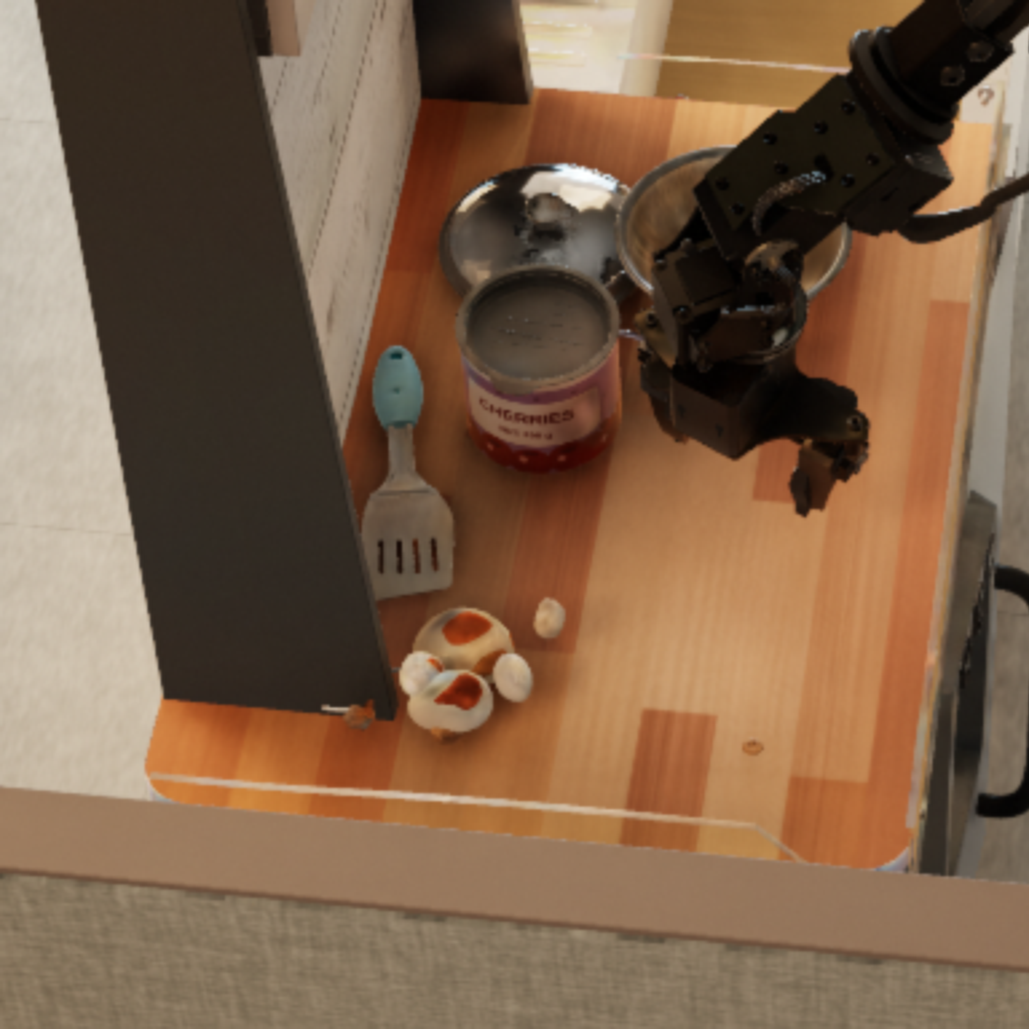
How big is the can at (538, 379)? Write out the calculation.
True size ≈ 8.3 cm
Endpoints: (535, 263), (542, 474)
Size in pixels = sqrt((542 - 535)^2 + (474 - 263)^2) = 211 px
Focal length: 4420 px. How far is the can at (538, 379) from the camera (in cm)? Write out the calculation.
Distance from the camera = focal length * true size / size in pixels = 4420 * 8.3 / 211 = 173.9 cm
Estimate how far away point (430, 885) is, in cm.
139.4
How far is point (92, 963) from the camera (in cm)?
144.1
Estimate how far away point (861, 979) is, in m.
1.39
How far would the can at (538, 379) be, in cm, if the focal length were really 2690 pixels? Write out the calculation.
Distance from the camera = focal length * true size / size in pixels = 2690 * 8.3 / 211 = 105.8 cm
